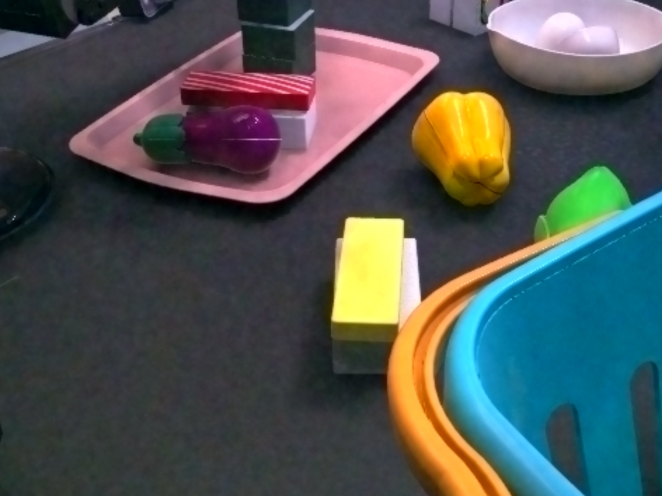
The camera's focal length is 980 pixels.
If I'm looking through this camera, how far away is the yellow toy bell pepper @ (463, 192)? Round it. 50 cm
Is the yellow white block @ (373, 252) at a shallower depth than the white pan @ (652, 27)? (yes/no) Yes
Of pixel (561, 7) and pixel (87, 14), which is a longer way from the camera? Pixel (561, 7)
